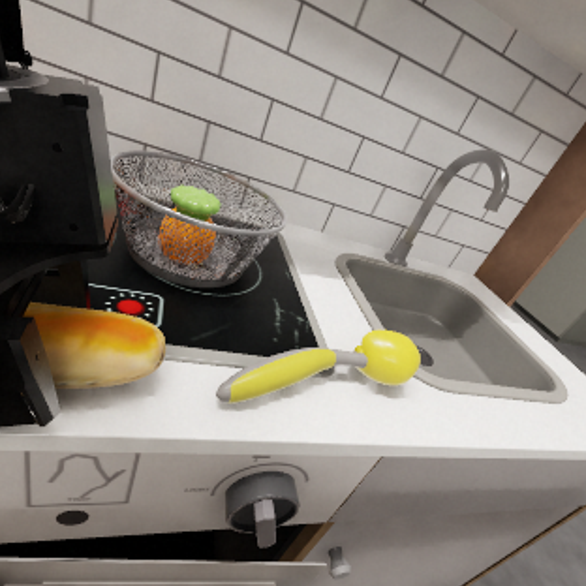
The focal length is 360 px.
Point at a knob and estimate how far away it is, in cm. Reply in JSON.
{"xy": [271, 509], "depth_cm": 18.4}
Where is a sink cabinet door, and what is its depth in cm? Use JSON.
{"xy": [423, 571], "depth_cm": 39.4}
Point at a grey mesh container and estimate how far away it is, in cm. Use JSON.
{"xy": [239, 256], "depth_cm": 24.0}
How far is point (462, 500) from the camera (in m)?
0.287
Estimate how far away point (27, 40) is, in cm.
29.3
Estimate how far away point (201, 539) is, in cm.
46.9
